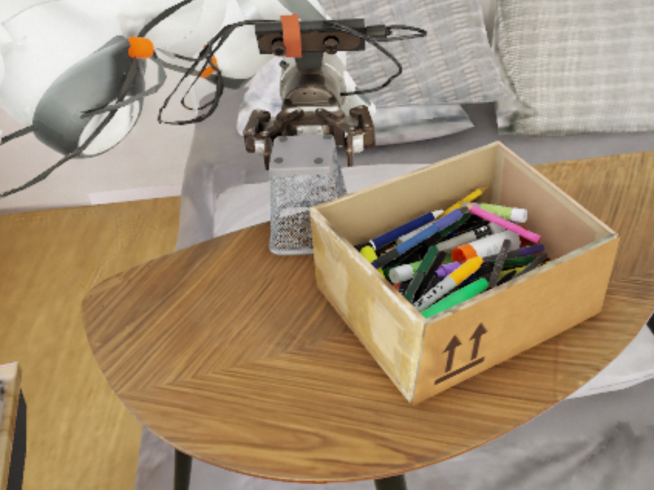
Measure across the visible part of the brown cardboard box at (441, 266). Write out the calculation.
Physical size ≈ 26.4 cm
Edge pixels: (341, 317), (575, 200)
Apparent size = √((575 − 341)² + (317 − 200)²) = 262 px
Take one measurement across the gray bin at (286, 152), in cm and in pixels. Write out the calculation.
Physical size ≈ 13.7 cm
Edge pixels: (308, 134), (308, 255)
Apparent size = 255 − 134 = 121 px
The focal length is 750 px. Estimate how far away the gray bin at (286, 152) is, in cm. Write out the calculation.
Distance from the camera = focal length × physical size / apparent size = 750 × 13.7 / 121 = 84.9 cm
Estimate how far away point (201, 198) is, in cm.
186.6
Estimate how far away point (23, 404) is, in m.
1.059
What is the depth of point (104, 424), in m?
1.980
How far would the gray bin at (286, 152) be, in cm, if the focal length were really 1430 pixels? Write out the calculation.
Distance from the camera = focal length × physical size / apparent size = 1430 × 13.7 / 121 = 161.9 cm
